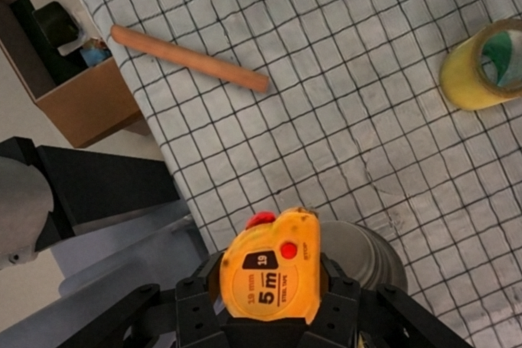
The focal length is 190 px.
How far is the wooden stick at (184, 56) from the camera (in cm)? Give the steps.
Actual size ≈ 24.2 cm
Edge pixels: (110, 31), (268, 85)
Size in pixels = √((268 − 110)² + (85 − 31)²) = 167 px
Distance = focal length × actual size ÷ size in pixels = 190 × 24.2 ÷ 167 = 27.5 cm
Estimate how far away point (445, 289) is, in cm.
30.1
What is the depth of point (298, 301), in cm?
11.9
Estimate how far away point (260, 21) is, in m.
0.300
